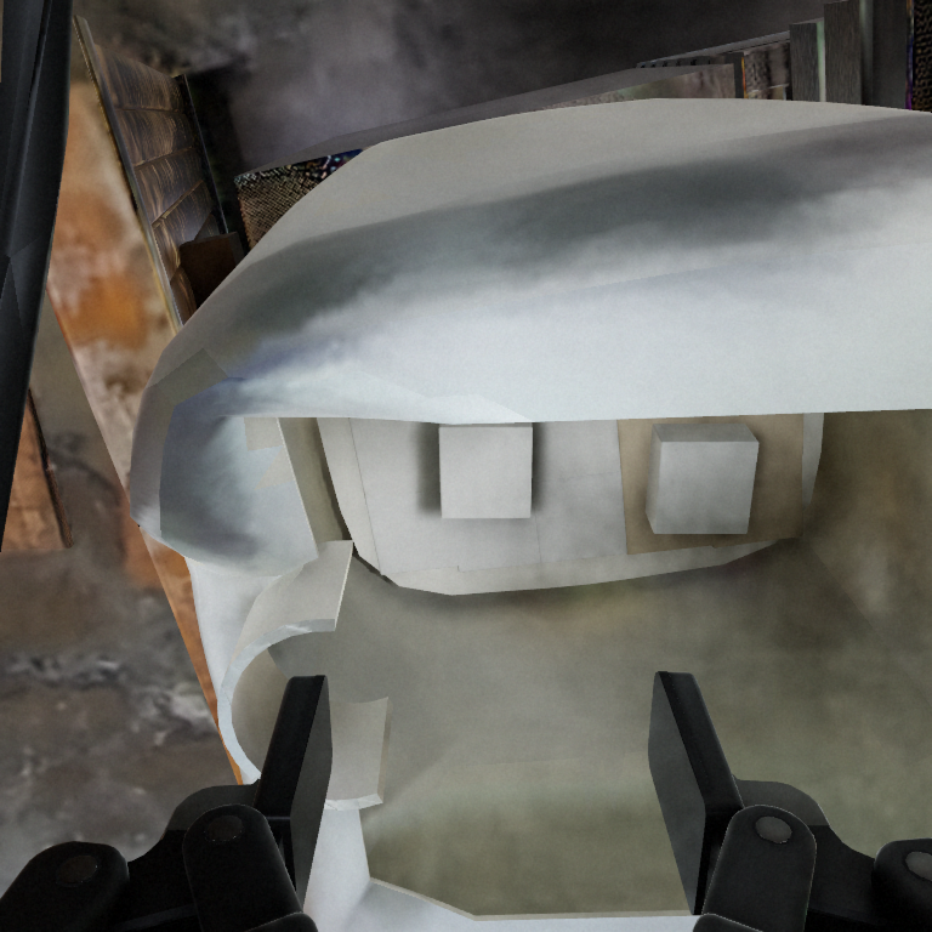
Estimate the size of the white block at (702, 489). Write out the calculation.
Physical size ≈ 5.4 cm
Edge pixels: (702, 423), (702, 533)
Size in pixels = 533 - 423 = 110 px
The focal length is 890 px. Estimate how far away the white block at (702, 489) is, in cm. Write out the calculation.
Depth = focal length × physical size / size in pixels = 890 × 5.4 / 110 = 43.7 cm
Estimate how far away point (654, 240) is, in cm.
18.6
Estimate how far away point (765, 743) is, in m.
0.370
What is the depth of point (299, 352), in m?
0.189
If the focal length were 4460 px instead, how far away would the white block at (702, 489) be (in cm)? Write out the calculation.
Depth = focal length × physical size / size in pixels = 4460 × 5.4 / 110 = 218.9 cm
